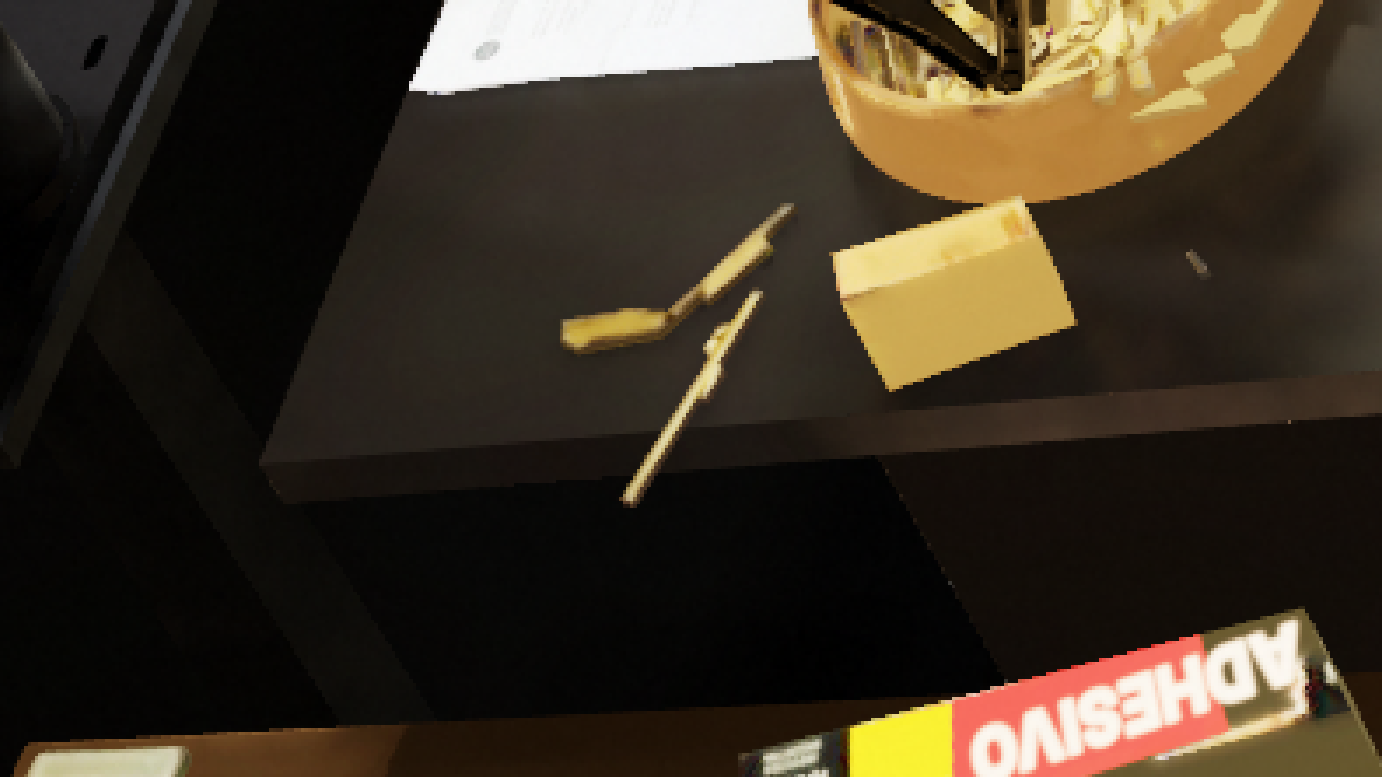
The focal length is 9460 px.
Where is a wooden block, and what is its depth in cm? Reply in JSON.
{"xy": [1002, 260], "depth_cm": 276.1}
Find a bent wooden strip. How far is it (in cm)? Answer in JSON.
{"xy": [736, 267], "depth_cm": 285.2}
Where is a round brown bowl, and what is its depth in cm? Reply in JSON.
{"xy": [967, 134], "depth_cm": 280.0}
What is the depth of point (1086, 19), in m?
2.849
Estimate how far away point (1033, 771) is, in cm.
273.5
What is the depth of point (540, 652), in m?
3.246
